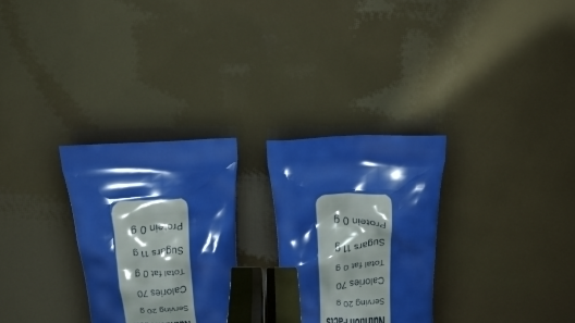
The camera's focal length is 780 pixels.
The range from the camera to point (2,8) is 21.0 centimeters.
As the crow flies, point (151,110) to point (389,35) is 7.0 centimeters.
A string stretched from point (2,8) to point (497,113) would measure 14.0 centimeters.
Point (371,184) sits 22.5 centimeters from the camera.
From the lens, point (389,35) is about 21.5 centimeters away.
The image puts point (497,113) at a depth of 22.5 centimeters.
